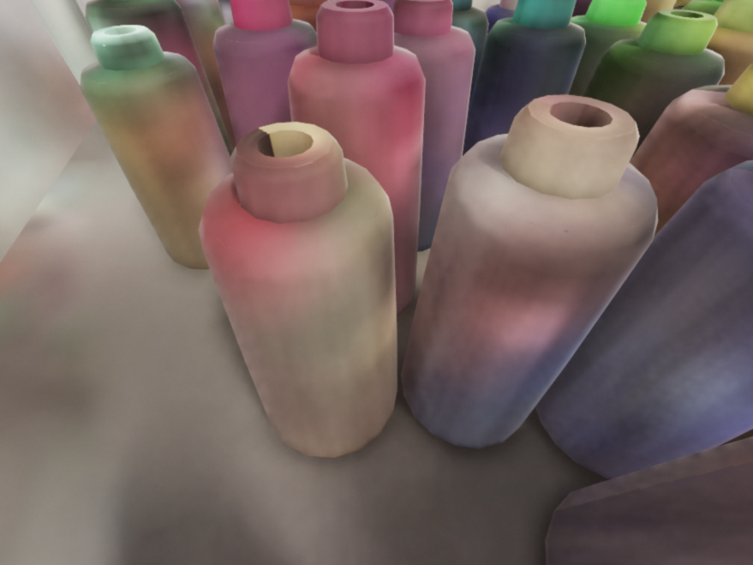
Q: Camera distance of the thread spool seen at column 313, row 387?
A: 3.9 in
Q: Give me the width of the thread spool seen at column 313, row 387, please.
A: 1.8 in
